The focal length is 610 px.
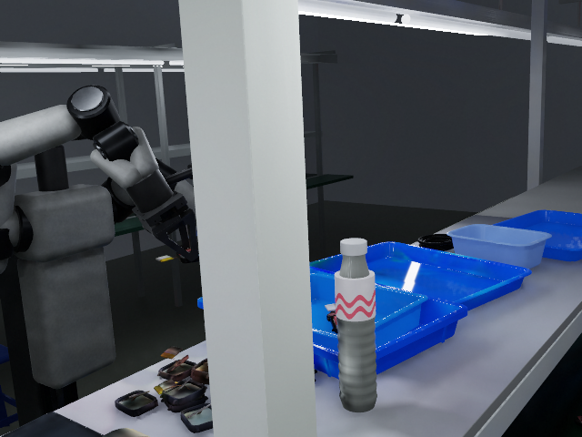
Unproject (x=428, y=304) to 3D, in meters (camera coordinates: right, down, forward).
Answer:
(0.198, 0.123, 0.877)

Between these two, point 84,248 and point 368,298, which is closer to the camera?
point 368,298

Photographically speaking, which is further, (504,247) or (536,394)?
(536,394)

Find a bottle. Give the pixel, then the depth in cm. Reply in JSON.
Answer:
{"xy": [354, 316], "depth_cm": 63.4}

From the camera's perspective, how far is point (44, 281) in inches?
48.35

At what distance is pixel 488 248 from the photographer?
113.5 centimetres

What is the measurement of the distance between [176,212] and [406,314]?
14.32 inches

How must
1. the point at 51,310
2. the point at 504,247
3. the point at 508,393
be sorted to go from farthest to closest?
the point at 51,310 → the point at 504,247 → the point at 508,393

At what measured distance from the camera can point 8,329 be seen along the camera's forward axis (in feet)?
4.564

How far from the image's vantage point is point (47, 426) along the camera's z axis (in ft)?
2.125

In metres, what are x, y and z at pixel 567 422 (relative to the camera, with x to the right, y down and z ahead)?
(0.630, 0.465, 1.390)

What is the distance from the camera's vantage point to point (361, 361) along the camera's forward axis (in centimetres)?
64.4

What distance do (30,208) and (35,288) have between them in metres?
0.172

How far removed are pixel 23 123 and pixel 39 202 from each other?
1.133 feet

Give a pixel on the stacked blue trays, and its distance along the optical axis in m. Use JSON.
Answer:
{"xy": [421, 338], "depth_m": 0.783}

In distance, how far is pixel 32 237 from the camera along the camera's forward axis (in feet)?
3.877

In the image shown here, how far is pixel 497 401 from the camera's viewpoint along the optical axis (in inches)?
26.75

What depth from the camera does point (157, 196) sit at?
2.914 feet

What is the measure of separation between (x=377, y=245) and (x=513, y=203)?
2.342ft
